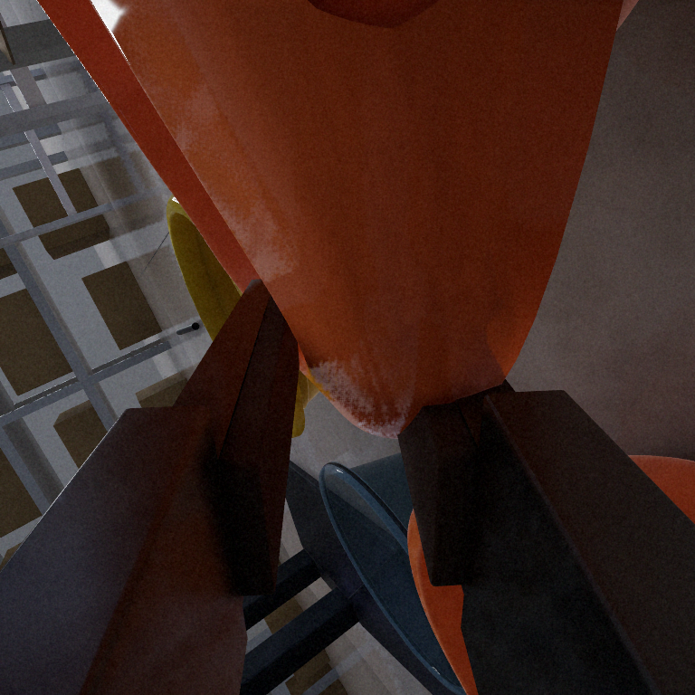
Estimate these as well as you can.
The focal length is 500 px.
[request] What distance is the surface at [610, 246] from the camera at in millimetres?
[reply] The camera is 260 millimetres from the surface at [610, 246].
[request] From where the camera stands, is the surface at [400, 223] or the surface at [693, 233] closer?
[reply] It's the surface at [400, 223].
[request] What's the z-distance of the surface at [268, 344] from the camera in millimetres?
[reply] I'd say 59 millimetres.
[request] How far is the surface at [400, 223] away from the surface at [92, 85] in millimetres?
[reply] Close to 1531 millimetres.
